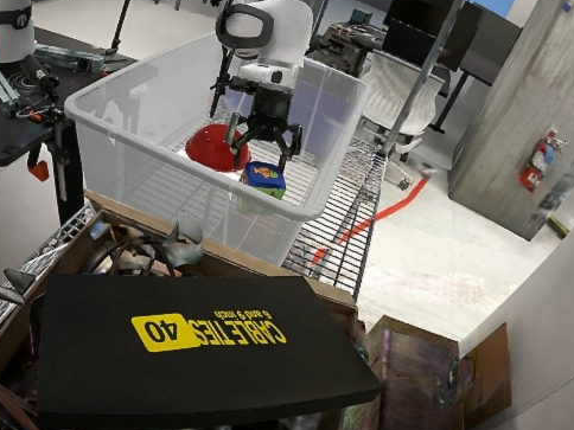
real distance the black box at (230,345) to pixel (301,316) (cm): 8.2
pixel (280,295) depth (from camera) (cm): 36.0
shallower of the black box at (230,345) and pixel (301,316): black box at (230,345)
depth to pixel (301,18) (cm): 64.7
